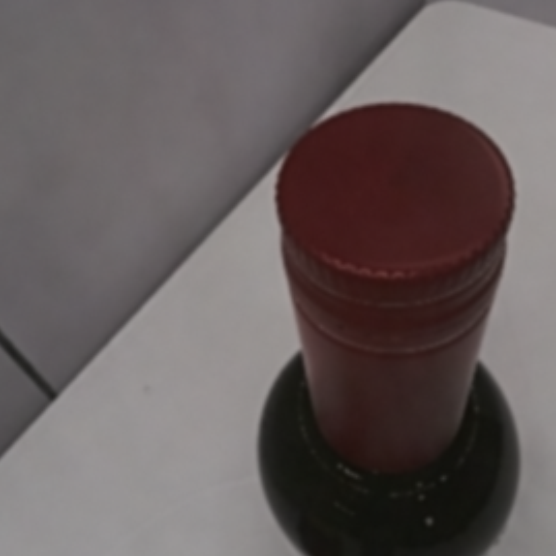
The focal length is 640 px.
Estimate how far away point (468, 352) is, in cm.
8.9
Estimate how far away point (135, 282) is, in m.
0.341
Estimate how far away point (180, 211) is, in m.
0.351
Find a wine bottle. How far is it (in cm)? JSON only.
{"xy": [358, 519], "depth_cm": 12.3}
